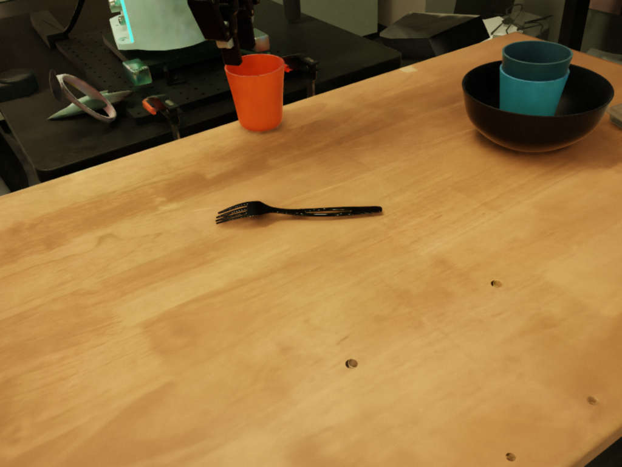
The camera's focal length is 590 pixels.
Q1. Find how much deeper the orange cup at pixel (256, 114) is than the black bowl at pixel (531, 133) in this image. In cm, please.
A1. 11 centimeters

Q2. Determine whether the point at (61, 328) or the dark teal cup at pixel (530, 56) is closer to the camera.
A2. The point at (61, 328)

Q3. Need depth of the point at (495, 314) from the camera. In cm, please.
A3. 50 centimeters

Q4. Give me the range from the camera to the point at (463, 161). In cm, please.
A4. 71 centimeters

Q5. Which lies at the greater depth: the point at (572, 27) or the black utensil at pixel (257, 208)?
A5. The point at (572, 27)

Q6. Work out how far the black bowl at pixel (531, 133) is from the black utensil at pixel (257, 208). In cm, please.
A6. 32 centimeters

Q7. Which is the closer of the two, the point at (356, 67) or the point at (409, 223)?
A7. The point at (409, 223)

